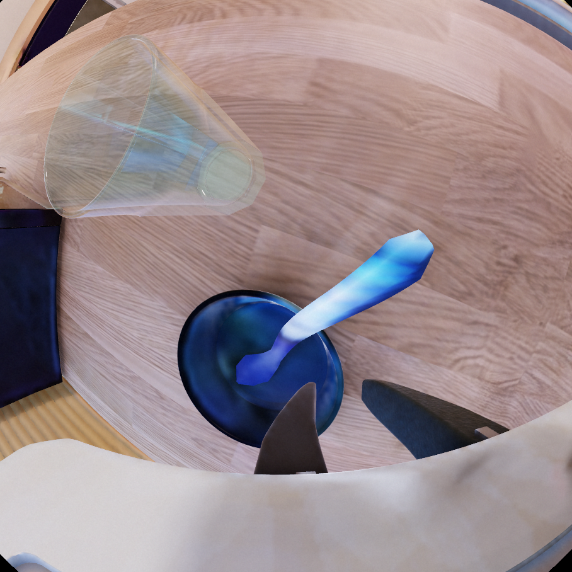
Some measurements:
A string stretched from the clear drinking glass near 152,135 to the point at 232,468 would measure 30.7cm.
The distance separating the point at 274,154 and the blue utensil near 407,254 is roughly 13.7cm.
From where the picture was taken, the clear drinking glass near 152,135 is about 7.4cm away.
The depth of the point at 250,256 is 20.7cm.
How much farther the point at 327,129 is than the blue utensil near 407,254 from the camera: 7.5cm.
